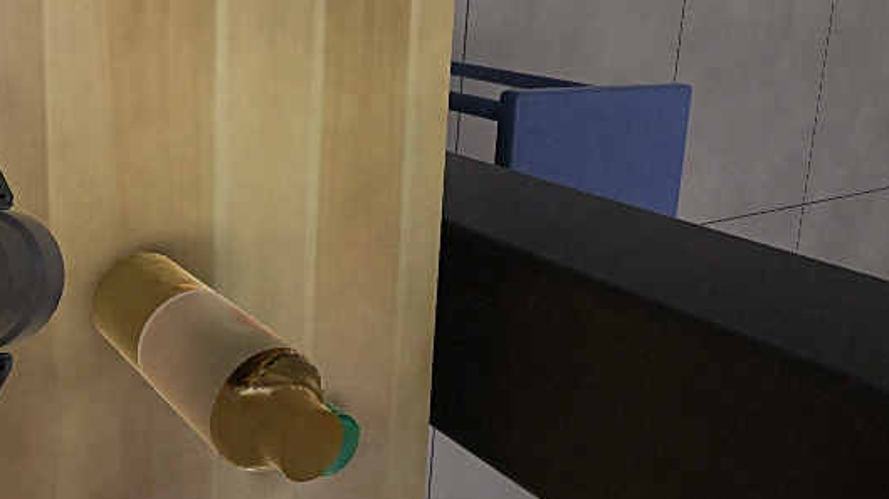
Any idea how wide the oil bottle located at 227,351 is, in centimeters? ~4.3 cm.
